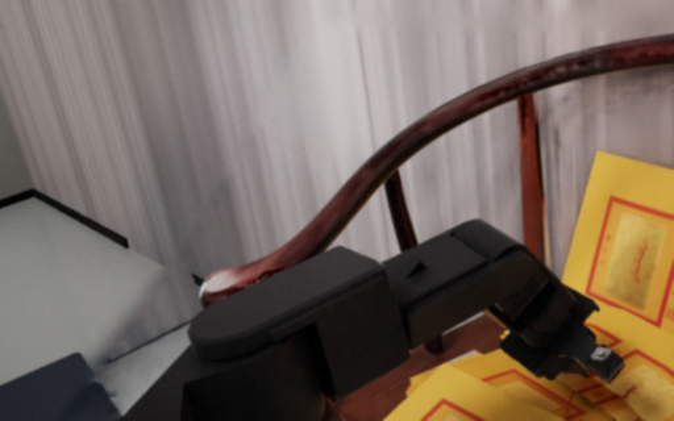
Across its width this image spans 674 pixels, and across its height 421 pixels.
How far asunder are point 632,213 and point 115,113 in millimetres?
1880

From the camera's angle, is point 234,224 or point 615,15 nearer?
point 615,15

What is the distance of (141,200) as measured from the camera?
2464 millimetres

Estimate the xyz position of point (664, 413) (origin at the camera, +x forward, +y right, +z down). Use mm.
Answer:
(729, 348, 216)

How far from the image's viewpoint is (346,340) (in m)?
0.564

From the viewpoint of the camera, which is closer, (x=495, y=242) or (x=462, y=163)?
(x=495, y=242)

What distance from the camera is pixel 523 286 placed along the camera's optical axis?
2.175 feet

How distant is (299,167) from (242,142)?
0.768ft

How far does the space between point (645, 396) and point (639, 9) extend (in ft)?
1.553

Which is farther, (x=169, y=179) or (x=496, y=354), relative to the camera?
(x=169, y=179)

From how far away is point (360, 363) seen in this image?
22.61 inches

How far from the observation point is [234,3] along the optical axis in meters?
1.555

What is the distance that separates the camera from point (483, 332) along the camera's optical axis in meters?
1.006

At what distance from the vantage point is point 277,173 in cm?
168.0

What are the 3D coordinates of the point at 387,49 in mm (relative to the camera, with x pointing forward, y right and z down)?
(1234, 91, -290)

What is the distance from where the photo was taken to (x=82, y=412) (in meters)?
1.754

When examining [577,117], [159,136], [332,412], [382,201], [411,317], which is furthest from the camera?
[159,136]

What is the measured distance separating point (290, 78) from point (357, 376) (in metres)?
1.021

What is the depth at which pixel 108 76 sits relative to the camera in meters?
2.284

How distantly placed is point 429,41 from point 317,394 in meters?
0.744

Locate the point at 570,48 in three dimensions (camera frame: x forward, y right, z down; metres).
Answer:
(0.957, 0.326, -0.227)

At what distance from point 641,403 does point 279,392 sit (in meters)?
0.433

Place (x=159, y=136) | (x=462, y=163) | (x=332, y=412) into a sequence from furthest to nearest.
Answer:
(x=159, y=136), (x=462, y=163), (x=332, y=412)
